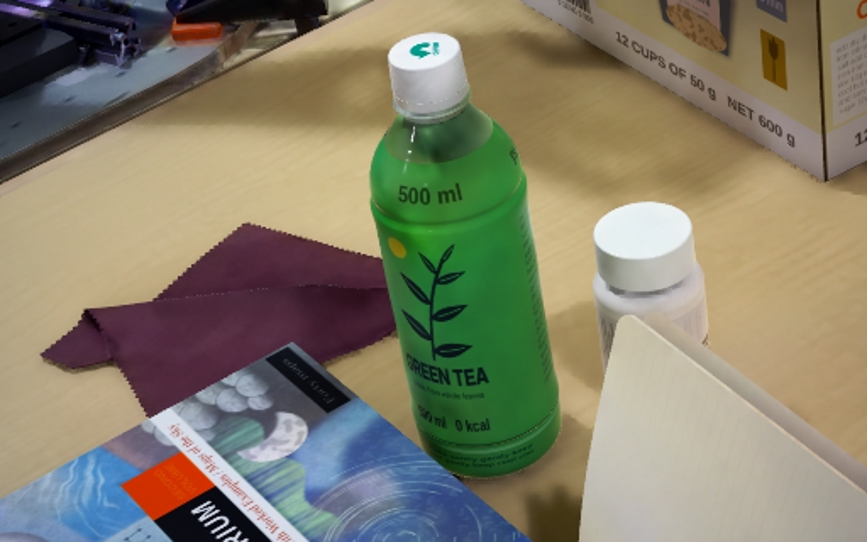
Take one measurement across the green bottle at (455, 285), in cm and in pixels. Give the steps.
Real size ~ 6.6 cm
Opposite edges: (389, 296), (540, 273)
Size in pixels = sqrt((540 - 389)**2 + (296 - 273)**2) = 153 px
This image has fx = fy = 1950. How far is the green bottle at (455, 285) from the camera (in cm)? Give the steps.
Distance from the camera = focal length * real size / size in pixels = 1950 * 6.6 / 153 = 84.1 cm
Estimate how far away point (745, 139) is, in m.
1.080
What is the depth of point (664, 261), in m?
0.852
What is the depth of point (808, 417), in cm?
88.6
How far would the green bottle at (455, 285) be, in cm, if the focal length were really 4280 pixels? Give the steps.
Distance from the camera = focal length * real size / size in pixels = 4280 * 6.6 / 153 = 184.6 cm
